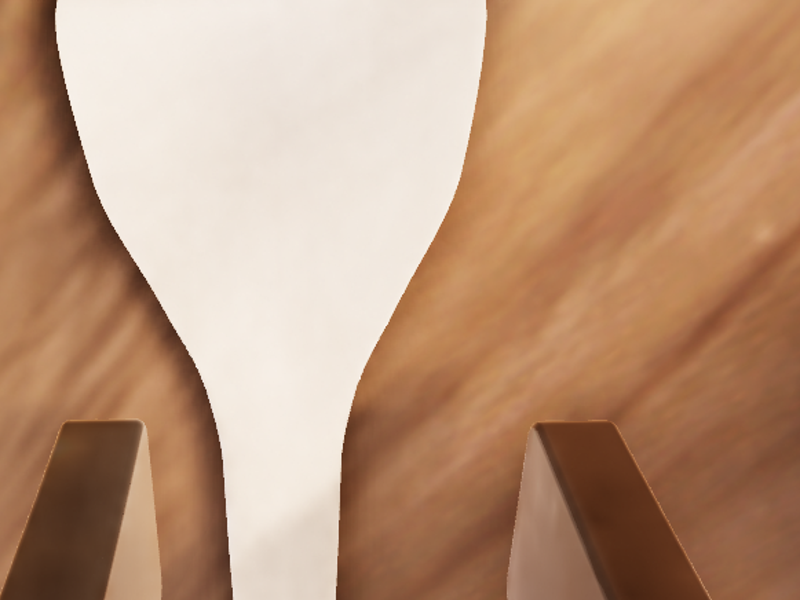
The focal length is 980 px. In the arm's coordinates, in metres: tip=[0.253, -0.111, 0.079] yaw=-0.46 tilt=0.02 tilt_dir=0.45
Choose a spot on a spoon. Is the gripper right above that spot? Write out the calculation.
Spoon: pixel (309, 128)
Going straight down, the gripper lands at: (325, 421)
Offset right in the picture: about -0.002 m
Offset up in the picture: about 0.029 m
Picture right, in the arm's axes = (cos(yaw), sin(yaw)) = (cos(-0.46), sin(-0.46)) = (0.896, -0.444)
Picture up, in the arm's axes = (-sin(yaw), cos(yaw)) = (0.444, 0.896)
Move = offset right * picture right + offset up * picture up = -0.002 * (0.896, -0.444) + 0.029 * (0.444, 0.896) = (0.011, 0.027) m
Goal = tip + move = (0.253, -0.111) + (0.011, 0.027) = (0.264, -0.084) m
Length of the move = sqrt(0.011^2 + 0.027^2) = 0.029 m
Lined up (within 0.02 m)? 0.029 >= 0.02, so no
